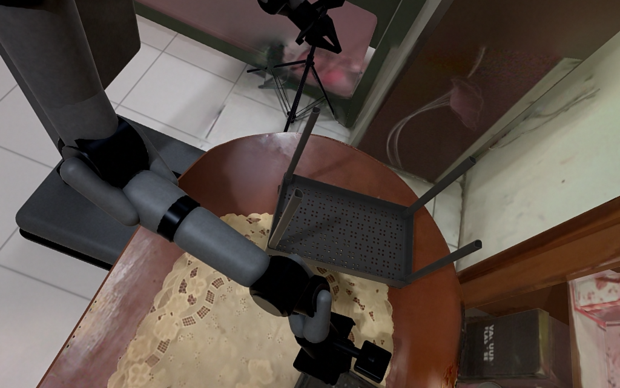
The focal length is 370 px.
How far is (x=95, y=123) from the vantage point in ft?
1.396

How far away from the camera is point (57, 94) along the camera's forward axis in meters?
0.391

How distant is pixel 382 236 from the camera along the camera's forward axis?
2.478ft

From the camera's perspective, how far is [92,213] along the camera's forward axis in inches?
43.54

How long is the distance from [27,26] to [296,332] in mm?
474

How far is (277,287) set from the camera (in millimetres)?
457

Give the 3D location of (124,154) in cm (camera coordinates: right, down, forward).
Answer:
(-22.8, -4.9, 45.2)

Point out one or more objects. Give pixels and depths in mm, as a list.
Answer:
- dark grey leg pole (419, 202): 727 mm
- dark grey perforated tray (390, 209): 787 mm
- black tripod stand (290, 117): 1471 mm

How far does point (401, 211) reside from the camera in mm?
789

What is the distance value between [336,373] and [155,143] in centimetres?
100.9

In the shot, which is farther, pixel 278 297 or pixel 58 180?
pixel 58 180

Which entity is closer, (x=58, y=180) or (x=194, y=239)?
(x=194, y=239)

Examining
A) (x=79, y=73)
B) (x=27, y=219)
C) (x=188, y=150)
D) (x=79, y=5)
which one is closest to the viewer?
(x=79, y=73)

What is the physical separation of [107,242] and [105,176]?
73.7 centimetres

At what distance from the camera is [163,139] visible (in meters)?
1.277

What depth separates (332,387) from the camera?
0.634 metres

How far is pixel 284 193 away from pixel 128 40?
1.349 ft

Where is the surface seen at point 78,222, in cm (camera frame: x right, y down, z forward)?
(-68.1, 8.5, 108.4)
